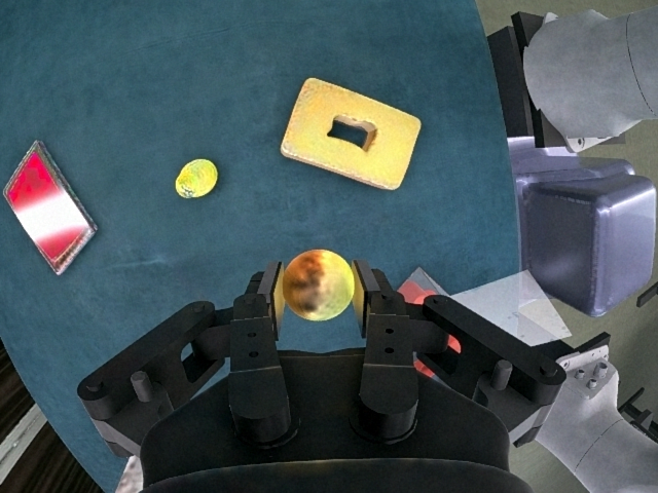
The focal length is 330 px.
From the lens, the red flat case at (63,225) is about twenty-six centimetres away.
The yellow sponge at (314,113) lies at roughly twenty-six centimetres from the camera.
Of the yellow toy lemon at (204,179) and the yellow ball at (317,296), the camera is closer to the yellow ball.
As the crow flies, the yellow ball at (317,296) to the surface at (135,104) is twenty-seven centimetres.
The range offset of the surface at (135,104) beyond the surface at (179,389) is seventeen centimetres.
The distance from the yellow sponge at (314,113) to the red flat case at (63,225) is twenty-seven centimetres.
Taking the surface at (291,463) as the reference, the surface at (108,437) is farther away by three centimetres.
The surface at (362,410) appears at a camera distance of six centimetres.
